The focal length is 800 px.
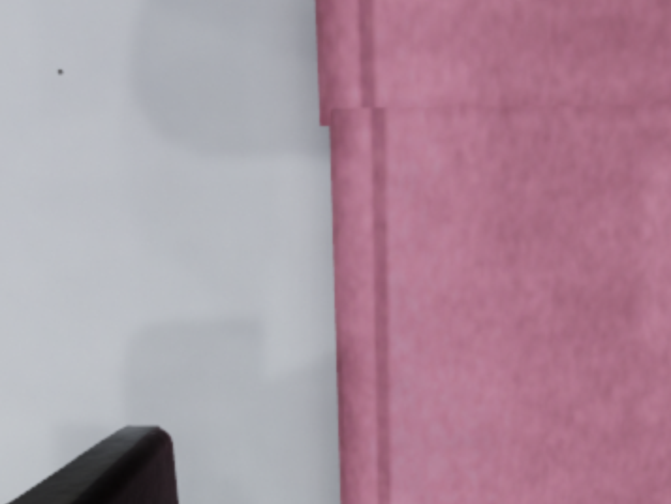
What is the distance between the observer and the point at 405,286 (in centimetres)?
13.3

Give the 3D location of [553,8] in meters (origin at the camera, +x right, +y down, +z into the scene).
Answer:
(0.034, -0.037, 0.121)

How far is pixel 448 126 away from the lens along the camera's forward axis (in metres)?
0.126

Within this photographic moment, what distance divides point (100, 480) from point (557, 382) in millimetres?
79

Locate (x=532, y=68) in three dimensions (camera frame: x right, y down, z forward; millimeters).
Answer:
(31, -29, 123)

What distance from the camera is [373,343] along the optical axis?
0.445 feet

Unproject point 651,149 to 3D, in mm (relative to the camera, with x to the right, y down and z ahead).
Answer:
(51, -16, 124)

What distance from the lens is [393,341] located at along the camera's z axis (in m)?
0.135

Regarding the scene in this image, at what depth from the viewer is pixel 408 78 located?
125 mm

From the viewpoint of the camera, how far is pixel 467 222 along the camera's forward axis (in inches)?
5.10

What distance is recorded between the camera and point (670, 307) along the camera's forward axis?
5.12 inches

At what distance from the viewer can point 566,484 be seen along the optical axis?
5.47 inches

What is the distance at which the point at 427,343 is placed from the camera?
13.5 centimetres
